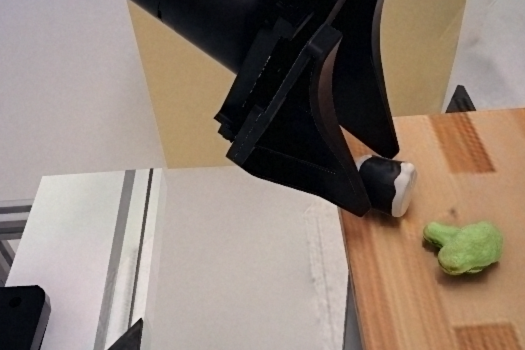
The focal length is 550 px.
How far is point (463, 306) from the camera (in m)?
0.290
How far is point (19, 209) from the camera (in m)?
0.378
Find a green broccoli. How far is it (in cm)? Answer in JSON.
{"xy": [483, 244], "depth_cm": 28.7}
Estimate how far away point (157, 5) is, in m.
0.290
